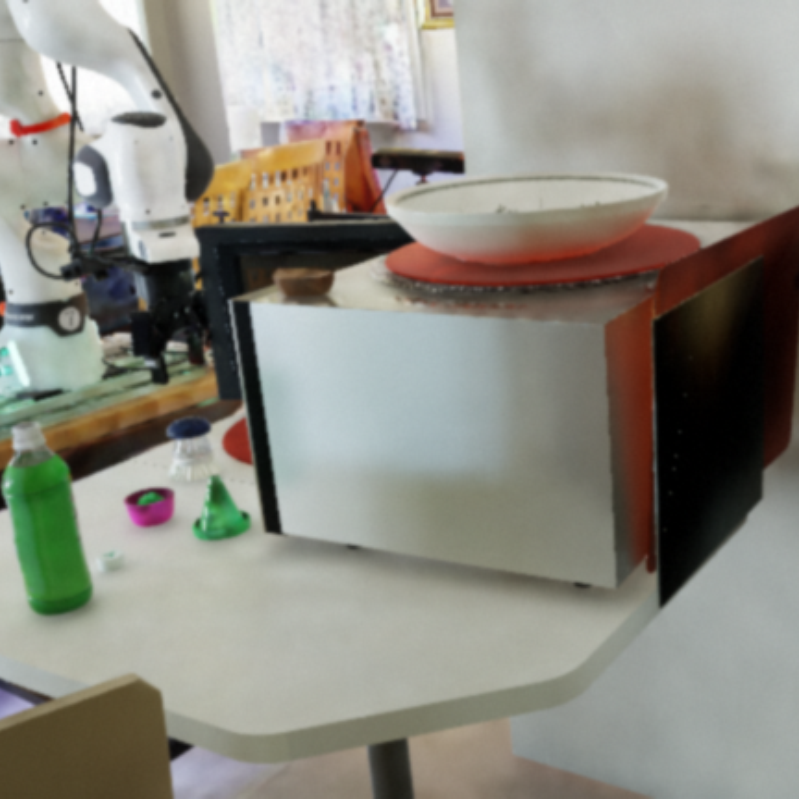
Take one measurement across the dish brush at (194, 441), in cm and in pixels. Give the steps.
True span ≈ 8.8 cm
Edges: (193, 416), (196, 480)
Span in the image = √((196 − 193)² + (480 − 416)²) = 64 px
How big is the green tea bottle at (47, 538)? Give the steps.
True span ≈ 20.8 cm
Edges: (24, 422), (63, 613)
Span in the image = √((63 − 24)² + (613 − 422)²) = 195 px
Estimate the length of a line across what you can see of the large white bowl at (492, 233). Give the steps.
True span ≈ 28.1 cm
Edges: (393, 218), (647, 218)
Span in the image = 647 − 393 = 254 px
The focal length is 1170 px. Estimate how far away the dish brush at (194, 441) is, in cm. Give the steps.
Depth = focal length × true span / span in the image = 1170 × 8.8 / 64 = 160.9 cm
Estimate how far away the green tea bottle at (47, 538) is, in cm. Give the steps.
Depth = focal length × true span / span in the image = 1170 × 20.8 / 195 = 124.8 cm
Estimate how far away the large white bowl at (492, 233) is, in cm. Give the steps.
Depth = focal length × true span / span in the image = 1170 × 28.1 / 254 = 129.4 cm
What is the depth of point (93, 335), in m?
1.895
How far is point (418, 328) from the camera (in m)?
1.182
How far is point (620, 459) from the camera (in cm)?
115.5
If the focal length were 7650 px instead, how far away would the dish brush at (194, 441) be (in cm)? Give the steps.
Depth = focal length × true span / span in the image = 7650 × 8.8 / 64 = 1051.9 cm
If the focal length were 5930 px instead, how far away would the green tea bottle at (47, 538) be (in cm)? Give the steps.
Depth = focal length × true span / span in the image = 5930 × 20.8 / 195 = 632.5 cm
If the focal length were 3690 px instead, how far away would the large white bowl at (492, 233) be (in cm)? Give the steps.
Depth = focal length × true span / span in the image = 3690 × 28.1 / 254 = 408.2 cm
